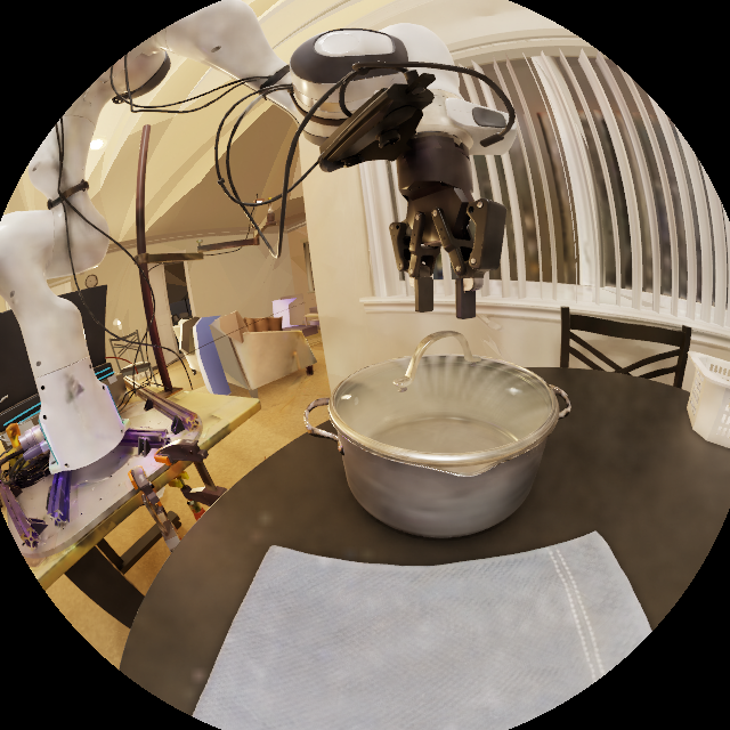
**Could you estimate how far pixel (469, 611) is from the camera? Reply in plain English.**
Pixel (469, 611) lies at roughly 13.5 cm from the camera.

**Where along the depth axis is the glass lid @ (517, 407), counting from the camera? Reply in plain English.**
Judging by eye, the glass lid @ (517, 407) is 20.6 cm from the camera.

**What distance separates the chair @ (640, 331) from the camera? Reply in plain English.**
Looking through the camera, the chair @ (640, 331) is about 49.8 cm away.

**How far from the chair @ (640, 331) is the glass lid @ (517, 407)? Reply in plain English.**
Taking depth into account, the glass lid @ (517, 407) and the chair @ (640, 331) are 75.8 cm apart.

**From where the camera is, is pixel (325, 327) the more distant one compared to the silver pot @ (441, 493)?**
Yes

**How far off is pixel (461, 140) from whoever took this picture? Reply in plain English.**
The range from the camera to pixel (461, 140) is 18.6 cm.

